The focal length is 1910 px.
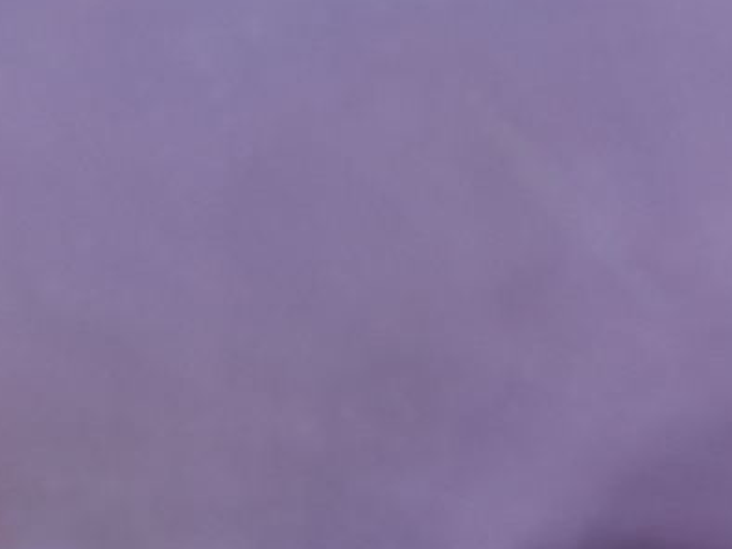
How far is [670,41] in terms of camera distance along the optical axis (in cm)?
17.3

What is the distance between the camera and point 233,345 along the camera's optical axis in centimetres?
18.0

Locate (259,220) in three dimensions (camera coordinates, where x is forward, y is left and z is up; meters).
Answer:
(0.178, 0.010, 0.005)

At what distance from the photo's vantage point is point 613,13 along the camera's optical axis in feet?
0.569

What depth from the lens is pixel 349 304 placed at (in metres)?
0.178

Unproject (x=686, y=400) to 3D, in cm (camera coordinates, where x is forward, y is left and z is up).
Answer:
(17.6, -3.0, -1.2)

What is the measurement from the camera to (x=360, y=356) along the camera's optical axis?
0.179 metres

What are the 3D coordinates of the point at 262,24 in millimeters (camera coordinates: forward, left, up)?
(176, 9, 23)

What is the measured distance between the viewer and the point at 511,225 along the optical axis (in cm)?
17.6

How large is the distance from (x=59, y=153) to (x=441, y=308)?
38mm

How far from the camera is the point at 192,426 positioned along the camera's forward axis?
0.593 feet

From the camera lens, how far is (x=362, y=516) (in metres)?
0.180

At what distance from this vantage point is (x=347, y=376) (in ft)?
0.587
